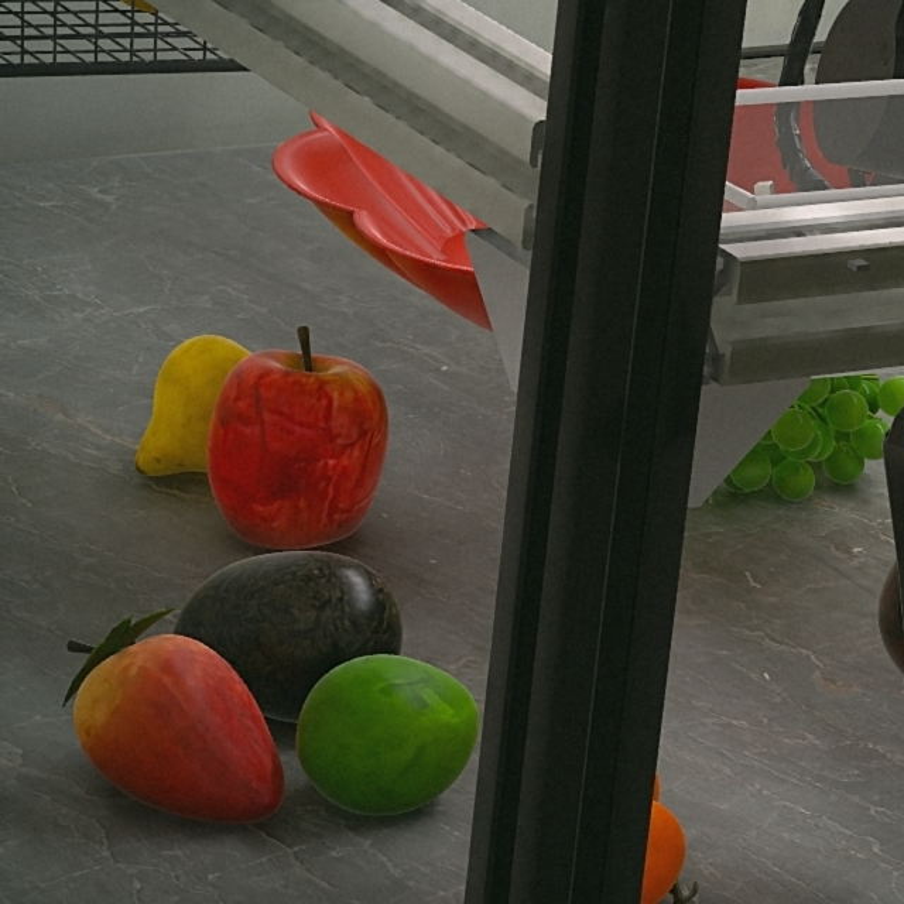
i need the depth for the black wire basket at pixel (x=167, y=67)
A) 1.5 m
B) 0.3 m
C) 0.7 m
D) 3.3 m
A
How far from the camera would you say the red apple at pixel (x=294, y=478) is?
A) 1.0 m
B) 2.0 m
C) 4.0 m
B
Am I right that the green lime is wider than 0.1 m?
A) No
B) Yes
A
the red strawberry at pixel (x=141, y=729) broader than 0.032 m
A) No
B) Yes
B
